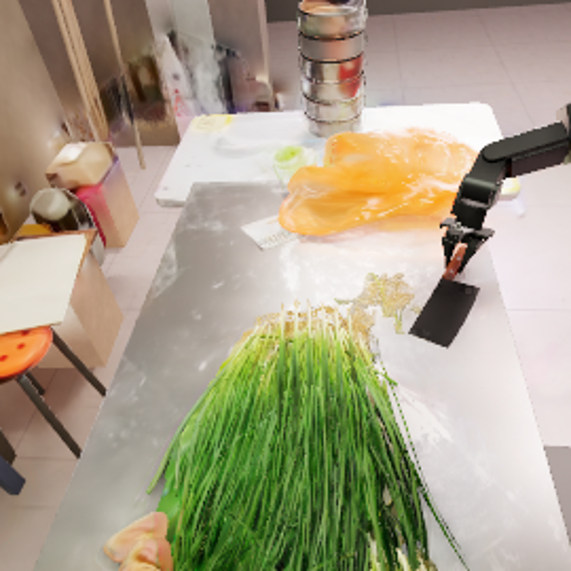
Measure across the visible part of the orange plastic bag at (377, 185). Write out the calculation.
Physical size: about 22.4 cm
Opposite edges: (366, 131), (384, 219)
Apparent size = sqrt((384 - 366)^2 + (219 - 131)^2) = 90 px
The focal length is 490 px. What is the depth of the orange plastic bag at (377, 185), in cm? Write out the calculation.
Depth = focal length * physical size / apparent size = 490 * 22.4 / 90 = 122.0 cm
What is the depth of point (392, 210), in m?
1.156
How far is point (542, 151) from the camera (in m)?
0.938
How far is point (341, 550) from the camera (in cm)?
68.9
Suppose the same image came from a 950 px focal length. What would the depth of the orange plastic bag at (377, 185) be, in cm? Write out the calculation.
Depth = focal length * physical size / apparent size = 950 * 22.4 / 90 = 236.4 cm
